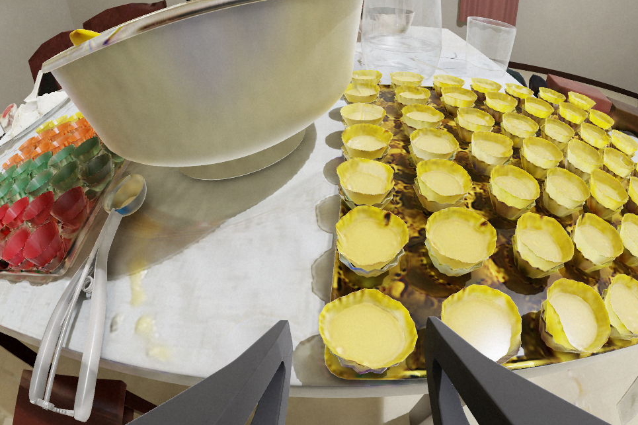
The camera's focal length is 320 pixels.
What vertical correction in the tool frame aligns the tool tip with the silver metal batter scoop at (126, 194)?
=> 0.3 cm up.
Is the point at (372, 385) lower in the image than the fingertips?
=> Yes.
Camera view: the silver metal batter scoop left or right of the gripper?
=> Left.
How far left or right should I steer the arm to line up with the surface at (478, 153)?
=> 9.9 cm to the right.
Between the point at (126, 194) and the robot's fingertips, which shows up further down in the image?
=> The robot's fingertips.
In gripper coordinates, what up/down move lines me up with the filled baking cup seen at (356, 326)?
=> 2.1 cm down.
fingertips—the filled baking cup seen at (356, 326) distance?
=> 3.4 cm.
